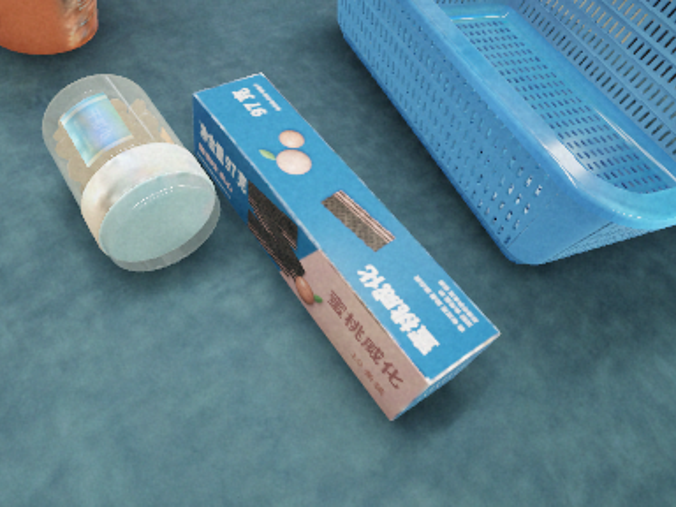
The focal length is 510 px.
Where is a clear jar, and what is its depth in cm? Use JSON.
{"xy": [73, 141], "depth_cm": 26.5}
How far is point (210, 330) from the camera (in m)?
0.278
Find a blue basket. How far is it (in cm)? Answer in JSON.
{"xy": [567, 222], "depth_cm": 27.3}
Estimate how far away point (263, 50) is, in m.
0.436
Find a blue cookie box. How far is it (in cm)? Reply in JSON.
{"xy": [261, 152], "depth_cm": 28.8}
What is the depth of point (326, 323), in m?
0.279
